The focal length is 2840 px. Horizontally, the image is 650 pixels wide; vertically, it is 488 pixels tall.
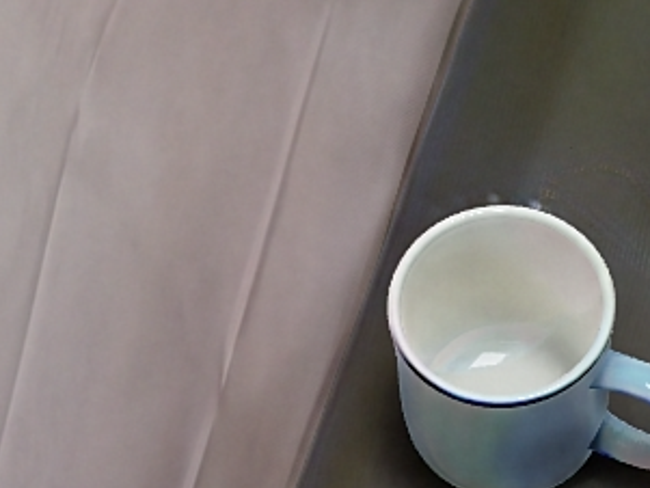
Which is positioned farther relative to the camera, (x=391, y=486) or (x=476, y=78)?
(x=476, y=78)

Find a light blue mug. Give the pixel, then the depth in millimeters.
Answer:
(474, 378), 1104 millimeters

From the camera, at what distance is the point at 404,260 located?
1.029 metres

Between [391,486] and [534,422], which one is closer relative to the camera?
[534,422]

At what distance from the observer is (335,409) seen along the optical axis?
1.109m

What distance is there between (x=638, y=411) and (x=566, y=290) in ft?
0.224

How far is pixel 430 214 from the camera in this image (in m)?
1.148

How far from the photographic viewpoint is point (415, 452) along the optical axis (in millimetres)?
1098

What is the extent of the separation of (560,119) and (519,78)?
0.085 ft

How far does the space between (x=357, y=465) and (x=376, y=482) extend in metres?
0.011

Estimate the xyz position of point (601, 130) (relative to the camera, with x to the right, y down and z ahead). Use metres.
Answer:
(0.112, -0.046, 1.161)

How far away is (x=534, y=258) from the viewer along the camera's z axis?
41.56 inches

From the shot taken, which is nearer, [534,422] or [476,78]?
[534,422]

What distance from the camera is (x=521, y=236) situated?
3.430 feet

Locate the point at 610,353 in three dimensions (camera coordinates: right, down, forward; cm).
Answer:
(10.2, 3.9, 102.4)

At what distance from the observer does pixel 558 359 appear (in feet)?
3.624

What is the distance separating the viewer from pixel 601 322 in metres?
1.012

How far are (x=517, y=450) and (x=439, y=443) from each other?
3.1cm
